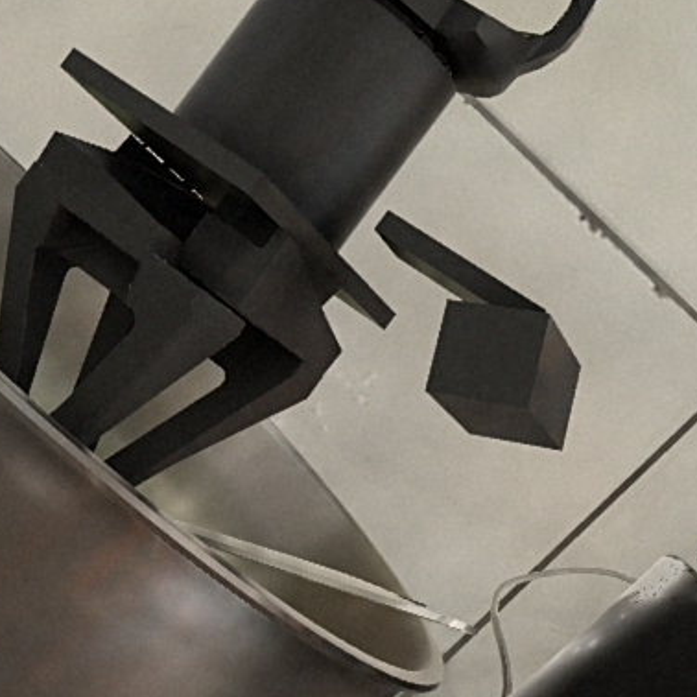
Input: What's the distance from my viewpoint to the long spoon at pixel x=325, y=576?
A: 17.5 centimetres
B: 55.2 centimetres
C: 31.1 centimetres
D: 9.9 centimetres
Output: C: 31.1 centimetres
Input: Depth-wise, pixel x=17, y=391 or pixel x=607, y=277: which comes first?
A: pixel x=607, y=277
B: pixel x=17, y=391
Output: B: pixel x=17, y=391
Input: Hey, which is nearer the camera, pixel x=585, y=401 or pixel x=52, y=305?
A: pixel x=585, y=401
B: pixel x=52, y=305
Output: B: pixel x=52, y=305
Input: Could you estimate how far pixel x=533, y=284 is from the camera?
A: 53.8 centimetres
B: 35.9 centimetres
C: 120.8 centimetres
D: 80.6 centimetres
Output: D: 80.6 centimetres
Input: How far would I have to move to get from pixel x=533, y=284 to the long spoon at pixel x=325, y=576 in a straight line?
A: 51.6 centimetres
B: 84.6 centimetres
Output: A: 51.6 centimetres
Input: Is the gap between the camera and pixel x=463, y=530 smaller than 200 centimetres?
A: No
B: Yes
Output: B: Yes
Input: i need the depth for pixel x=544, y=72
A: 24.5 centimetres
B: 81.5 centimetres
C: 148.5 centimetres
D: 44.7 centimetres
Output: B: 81.5 centimetres
